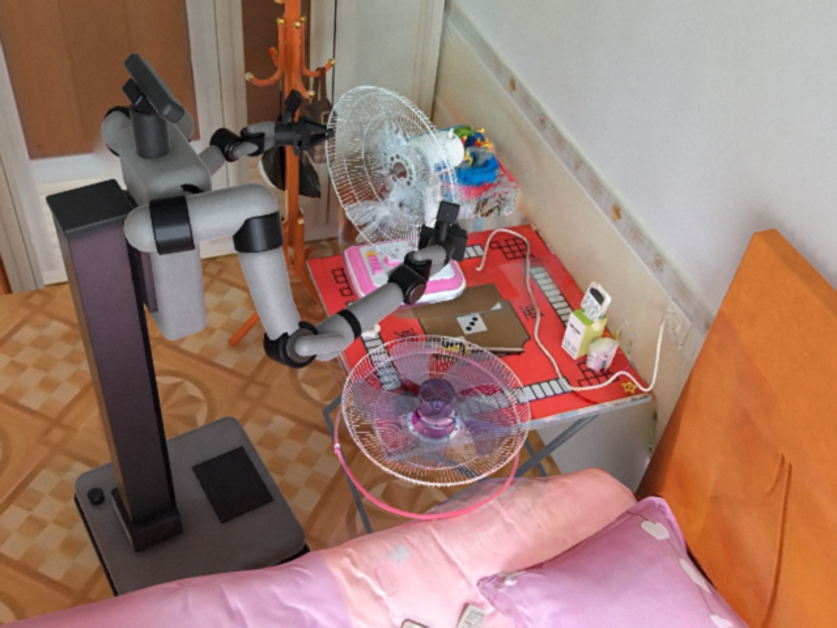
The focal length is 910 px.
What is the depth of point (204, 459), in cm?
248.0
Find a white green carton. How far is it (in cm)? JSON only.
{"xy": [573, 336], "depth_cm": 224.6}
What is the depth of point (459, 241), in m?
1.929
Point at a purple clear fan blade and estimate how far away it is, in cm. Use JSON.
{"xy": [485, 432], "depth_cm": 205.4}
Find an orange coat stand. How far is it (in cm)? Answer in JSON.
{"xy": [294, 47], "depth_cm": 242.6}
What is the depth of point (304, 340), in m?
1.635
